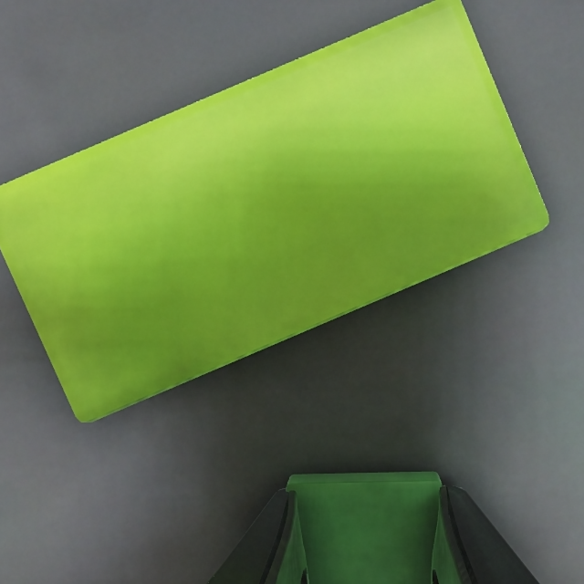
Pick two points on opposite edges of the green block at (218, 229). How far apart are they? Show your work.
Physical size: about 6.1 cm
Edges: (28, 311), (504, 108)
Apparent size = sqrt((504 - 28)^2 + (311 - 108)^2) = 517 px
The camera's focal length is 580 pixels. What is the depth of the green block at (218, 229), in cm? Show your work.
Distance from the camera = focal length * physical size / apparent size = 580 * 6.1 / 517 = 6.8 cm
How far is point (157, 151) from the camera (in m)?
0.067
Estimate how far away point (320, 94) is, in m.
0.067
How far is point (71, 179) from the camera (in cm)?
6.7
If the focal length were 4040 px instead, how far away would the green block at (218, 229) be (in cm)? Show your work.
Distance from the camera = focal length * physical size / apparent size = 4040 * 6.1 / 517 = 47.7 cm
